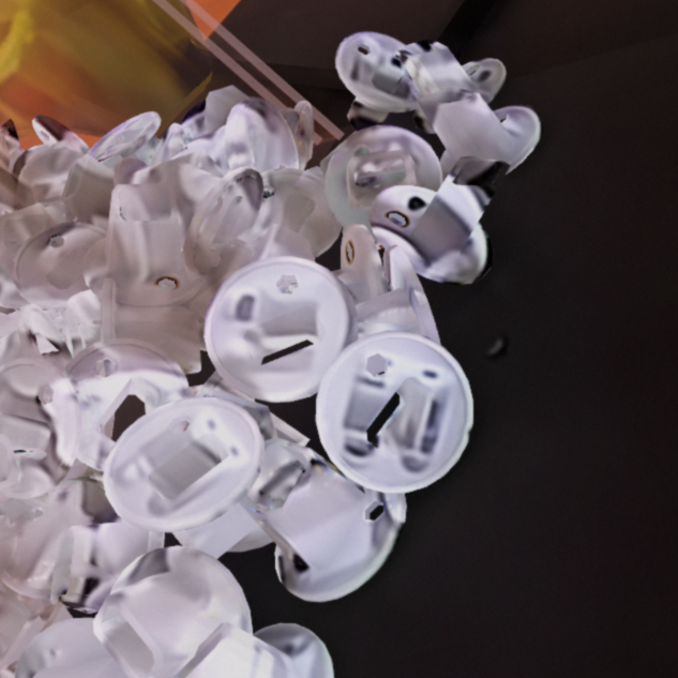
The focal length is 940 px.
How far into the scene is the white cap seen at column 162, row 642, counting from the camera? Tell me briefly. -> It's roughly 17.1 cm from the lens.
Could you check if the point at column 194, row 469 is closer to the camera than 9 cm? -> no
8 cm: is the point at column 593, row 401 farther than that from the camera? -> yes
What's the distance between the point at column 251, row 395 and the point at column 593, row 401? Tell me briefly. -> The distance is about 7.0 cm.
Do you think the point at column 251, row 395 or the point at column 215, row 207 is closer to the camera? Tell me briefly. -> Should be the point at column 251, row 395.
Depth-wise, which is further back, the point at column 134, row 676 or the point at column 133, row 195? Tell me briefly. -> The point at column 133, row 195 is the more distant one.
